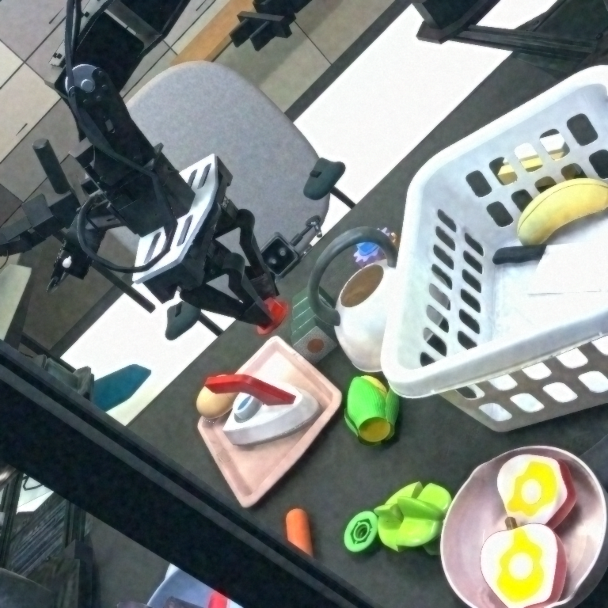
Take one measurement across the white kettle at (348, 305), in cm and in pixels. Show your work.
Physical span ≈ 12.4 cm
Edges: (343, 350), (357, 227)
Apparent span = √((357 − 343)² + (350 − 227)²) = 124 px
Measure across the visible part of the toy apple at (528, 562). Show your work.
Physical span ≈ 5.4 cm
Edges: (479, 562), (566, 562)
Apparent span = 566 − 479 = 87 px
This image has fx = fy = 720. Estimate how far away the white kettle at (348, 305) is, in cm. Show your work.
Distance = focal length × physical span / apparent span = 720 × 12.4 / 124 = 72.0 cm
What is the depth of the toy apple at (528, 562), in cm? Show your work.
Distance = focal length × physical span / apparent span = 720 × 5.4 / 87 = 44.7 cm
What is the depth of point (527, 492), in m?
0.472
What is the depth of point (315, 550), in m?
0.615
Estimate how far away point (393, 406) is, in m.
0.630
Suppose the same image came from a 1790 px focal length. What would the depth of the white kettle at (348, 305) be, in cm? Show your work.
Distance = focal length × physical span / apparent span = 1790 × 12.4 / 124 = 179.0 cm
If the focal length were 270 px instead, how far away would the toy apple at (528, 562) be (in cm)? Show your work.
Distance = focal length × physical span / apparent span = 270 × 5.4 / 87 = 16.8 cm
